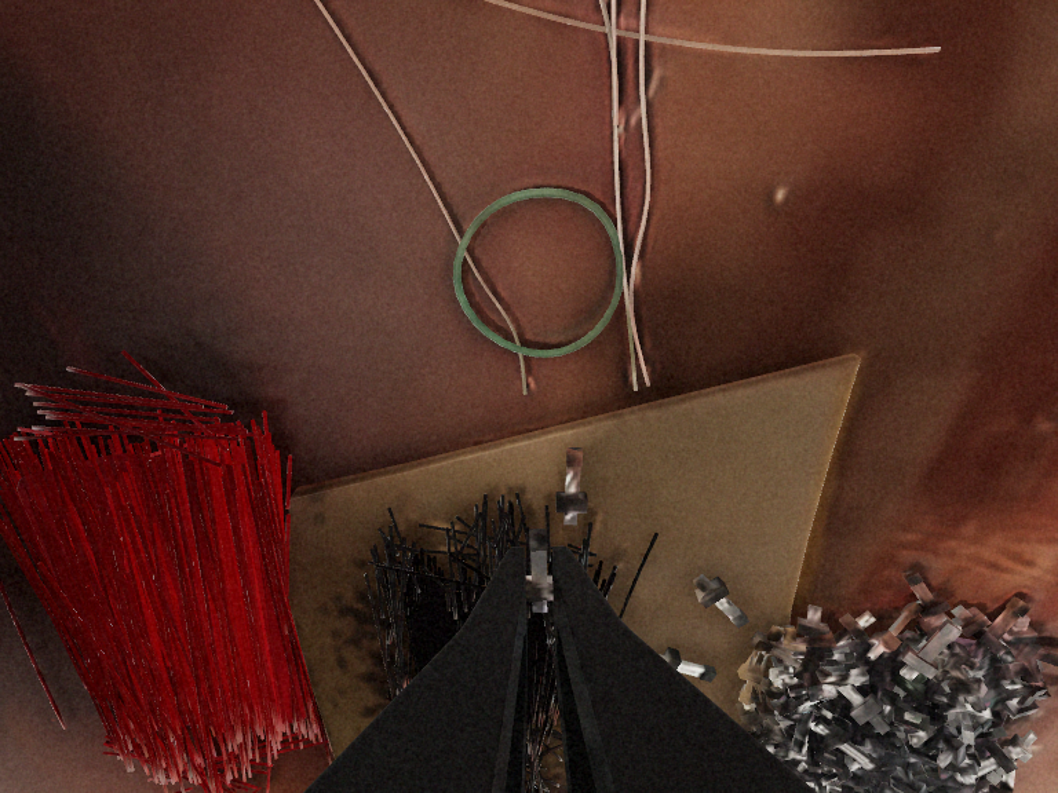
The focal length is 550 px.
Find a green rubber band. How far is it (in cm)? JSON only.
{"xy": [604, 215], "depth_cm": 10.3}
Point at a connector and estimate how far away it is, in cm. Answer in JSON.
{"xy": [537, 595], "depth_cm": 10.9}
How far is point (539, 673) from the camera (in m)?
0.150
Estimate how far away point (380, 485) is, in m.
0.126
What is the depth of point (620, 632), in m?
0.072
